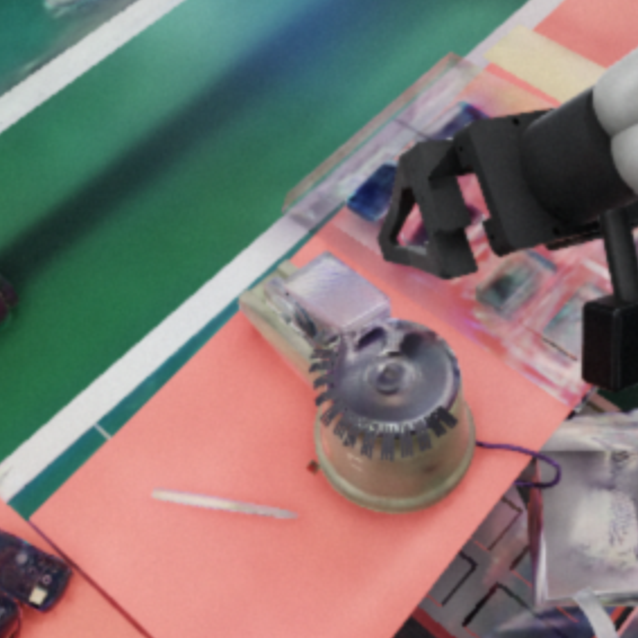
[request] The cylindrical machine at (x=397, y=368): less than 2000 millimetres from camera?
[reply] Yes.
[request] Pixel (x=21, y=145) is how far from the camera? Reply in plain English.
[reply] The distance from the camera to pixel (x=21, y=145) comes out to 1162 millimetres.
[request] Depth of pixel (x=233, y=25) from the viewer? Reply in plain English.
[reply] Along the camera's viewing axis, pixel (x=233, y=25) is 1252 millimetres out.
